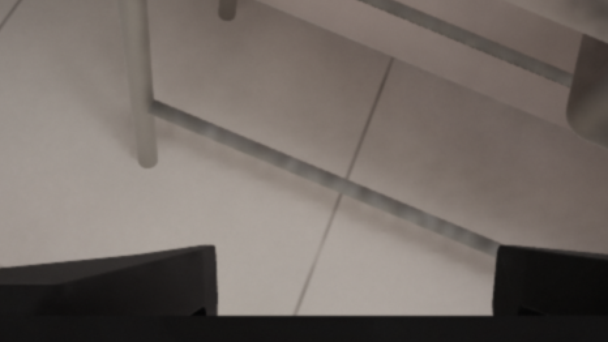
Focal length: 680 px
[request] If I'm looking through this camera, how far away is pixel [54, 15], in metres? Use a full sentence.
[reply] The camera sees pixel [54, 15] at a depth of 1.383 metres.
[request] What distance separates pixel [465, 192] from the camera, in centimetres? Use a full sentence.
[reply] The range from the camera to pixel [465, 192] is 137.4 centimetres.
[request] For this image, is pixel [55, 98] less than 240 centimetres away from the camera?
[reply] yes
